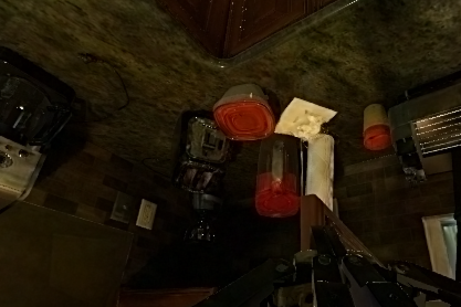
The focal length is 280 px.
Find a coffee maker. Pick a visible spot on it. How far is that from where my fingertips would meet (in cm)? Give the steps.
Where the fingertips would meet: at (322, 245), depth ≈ 16.7 cm
Coffee maker: at (10, 108), depth ≈ 69.8 cm
Forward = object depth − fingertip depth = 69.8 − 16.7 = 53.1 cm
Right of the fingertips ≈ -65.8 cm
Down from the fingertips ≈ -22.3 cm
Straight-line distance = √(forward² + right² + down²) = √(53.1² + (-65.8)² + (-22.3)²) = 87.4 cm
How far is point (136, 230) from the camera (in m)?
1.159
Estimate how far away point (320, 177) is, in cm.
88.3
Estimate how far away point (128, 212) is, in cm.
114.0
